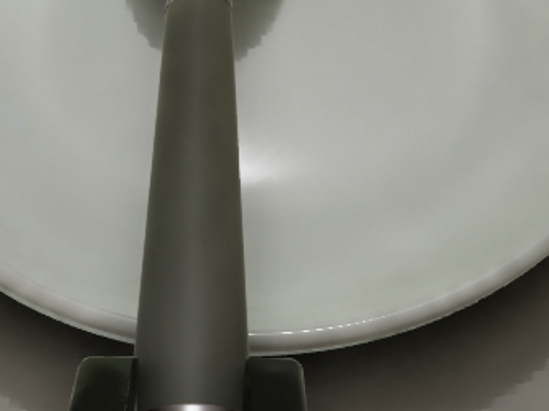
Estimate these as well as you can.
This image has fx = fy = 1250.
So how far is point (79, 155) from point (270, 334) in cm? -> 5.3 centimetres
Tell me by how much point (381, 141) is farther from the camera than point (464, 287). Use cm. -> 3.0 centimetres
Estimate depth: point (270, 334). Use cm. -> 18.1 centimetres
